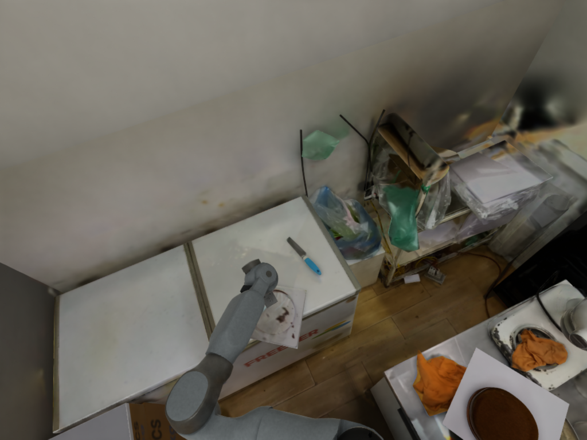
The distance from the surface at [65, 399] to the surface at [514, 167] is 7.1 feet.
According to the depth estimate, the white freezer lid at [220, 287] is 4.1 feet from the camera.
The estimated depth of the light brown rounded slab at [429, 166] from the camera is 3.6 feet.
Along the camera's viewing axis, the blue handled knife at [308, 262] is 4.2 feet out.
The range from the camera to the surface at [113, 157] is 3.3 feet.
